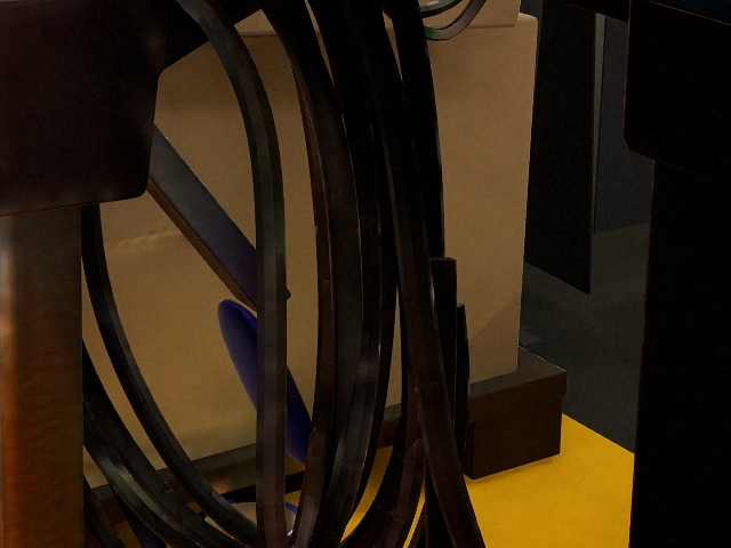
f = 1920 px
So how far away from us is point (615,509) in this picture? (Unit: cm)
Approx. 166.8 centimetres.

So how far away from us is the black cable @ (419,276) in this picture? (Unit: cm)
Approx. 33.8 centimetres.

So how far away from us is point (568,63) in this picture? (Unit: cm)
Approx. 203.1 centimetres.

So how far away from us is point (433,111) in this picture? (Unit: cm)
Approx. 36.5 centimetres.

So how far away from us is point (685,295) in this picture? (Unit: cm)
Approx. 35.5 centimetres.

